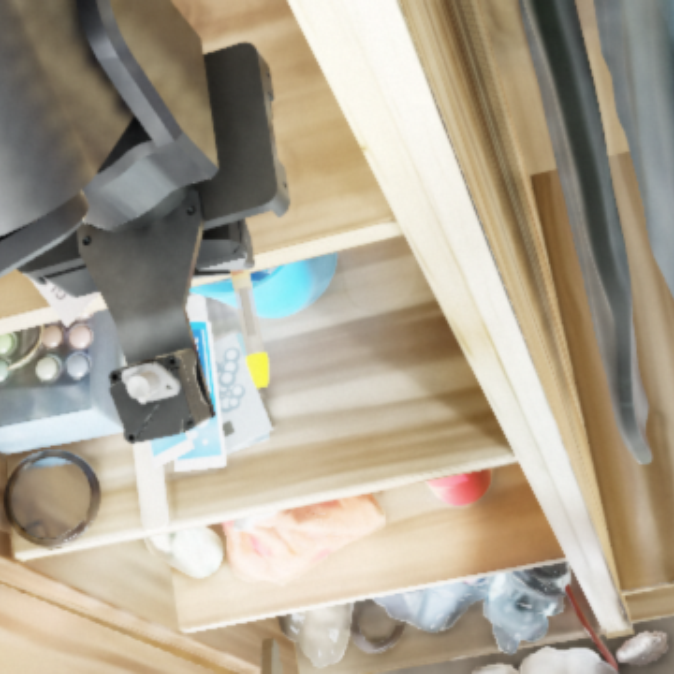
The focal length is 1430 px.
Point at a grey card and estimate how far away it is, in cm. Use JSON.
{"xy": [234, 394], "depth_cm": 103.1}
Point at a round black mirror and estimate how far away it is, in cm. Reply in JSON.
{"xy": [64, 493], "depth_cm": 103.7}
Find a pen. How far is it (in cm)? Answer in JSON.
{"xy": [249, 328], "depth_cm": 58.7}
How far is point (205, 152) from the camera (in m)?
0.464
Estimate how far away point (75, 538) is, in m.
1.026
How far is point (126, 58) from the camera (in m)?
0.419
